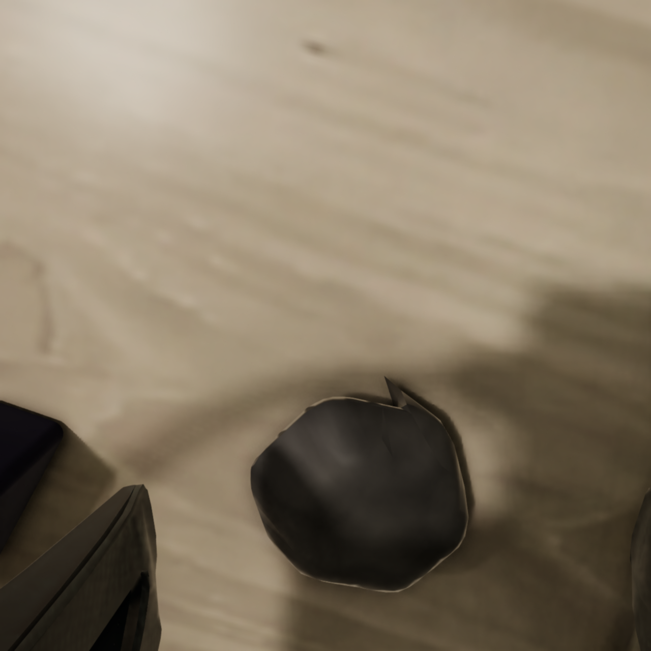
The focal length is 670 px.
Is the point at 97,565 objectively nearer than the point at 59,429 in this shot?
Yes

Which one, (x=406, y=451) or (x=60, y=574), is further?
(x=406, y=451)

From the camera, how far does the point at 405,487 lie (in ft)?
0.492

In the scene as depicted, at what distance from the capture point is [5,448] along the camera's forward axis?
0.151m

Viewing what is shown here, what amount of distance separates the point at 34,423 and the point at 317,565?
7.8 cm

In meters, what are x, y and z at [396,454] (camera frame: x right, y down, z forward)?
(0.016, 0.029, 0.150)

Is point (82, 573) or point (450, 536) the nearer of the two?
point (82, 573)

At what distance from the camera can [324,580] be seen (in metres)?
0.159

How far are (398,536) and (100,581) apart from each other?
0.089 m

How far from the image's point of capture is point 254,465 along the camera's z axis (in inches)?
6.18

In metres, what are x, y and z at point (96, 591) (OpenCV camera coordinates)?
(-0.026, 0.030, 0.076)

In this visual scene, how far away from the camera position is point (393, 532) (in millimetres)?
152

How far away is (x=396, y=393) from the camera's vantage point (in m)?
0.167

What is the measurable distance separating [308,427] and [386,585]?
0.042 meters

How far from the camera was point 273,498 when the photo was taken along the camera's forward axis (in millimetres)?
154

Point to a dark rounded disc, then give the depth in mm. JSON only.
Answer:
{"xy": [388, 471], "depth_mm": 149}

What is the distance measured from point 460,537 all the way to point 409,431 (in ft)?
0.093

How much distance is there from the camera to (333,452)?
0.491 ft
